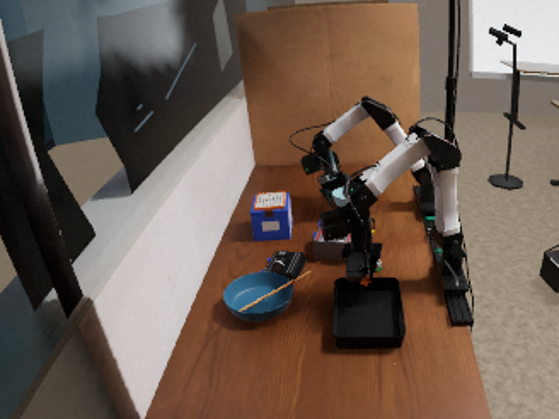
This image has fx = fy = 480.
depth of the black bin at [357, 324]
[a] 490 cm
[b] 123 cm
[c] 246 cm
-> [b] 123 cm
What's farther from the viewpoint: pixel [428, 275] or pixel [377, 344]?
[a] pixel [377, 344]
[b] pixel [428, 275]
-> [b] pixel [428, 275]
The blue bowl at [282, 300] — depth?
[a] 294 cm
[b] 137 cm
-> [b] 137 cm
What distance is pixel [113, 350] from the camera at?
[a] 90 cm
[b] 63 cm
-> [a] 90 cm
Camera distance of pixel [326, 312]?
[a] 82 cm
[b] 130 cm
-> [b] 130 cm
Pixel [203, 256] further away than pixel [278, 22]?
[a] No
[b] Yes
-> [a] No
Could you estimate how far pixel [103, 336] is from the camera?
[a] 20 cm
[b] 33 cm
[c] 53 cm
[d] 87 cm
-> [d] 87 cm
How far is pixel [428, 275] away from the black bin at [357, 324]?
[a] 33 cm
[b] 71 cm
-> [a] 33 cm
